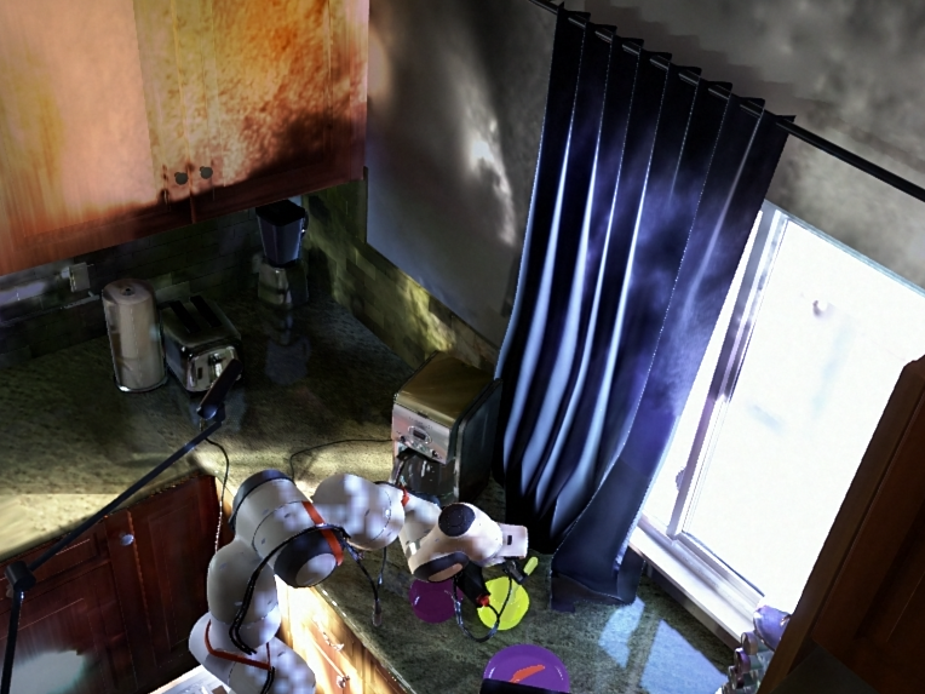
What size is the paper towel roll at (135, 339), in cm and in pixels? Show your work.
Real size ≈ 29.9 cm
Edges: (125, 278), (143, 388)
Apparent size = √((143 - 125)² + (388 - 278)²) = 111 px
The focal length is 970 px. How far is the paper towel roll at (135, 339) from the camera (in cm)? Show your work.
Distance from the camera = focal length · real size / apparent size = 970 · 29.9 / 111 = 261.3 cm
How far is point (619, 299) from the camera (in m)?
2.05
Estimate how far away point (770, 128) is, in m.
1.62
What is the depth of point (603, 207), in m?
1.97
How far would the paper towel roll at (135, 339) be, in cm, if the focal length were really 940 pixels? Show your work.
Distance from the camera = focal length · real size / apparent size = 940 · 29.9 / 111 = 253.2 cm
